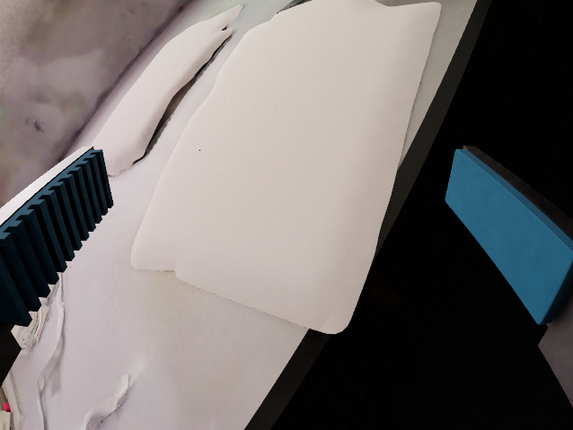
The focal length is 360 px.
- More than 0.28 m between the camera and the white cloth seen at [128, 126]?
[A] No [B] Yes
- [B] Yes
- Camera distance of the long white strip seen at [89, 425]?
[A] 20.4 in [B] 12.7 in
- [B] 12.7 in
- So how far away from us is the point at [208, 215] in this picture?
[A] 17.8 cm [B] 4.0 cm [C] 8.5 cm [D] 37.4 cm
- [D] 37.4 cm
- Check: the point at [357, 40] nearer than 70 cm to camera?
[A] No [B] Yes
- [B] Yes
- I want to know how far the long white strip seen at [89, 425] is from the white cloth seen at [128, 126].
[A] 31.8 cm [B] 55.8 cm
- [B] 55.8 cm
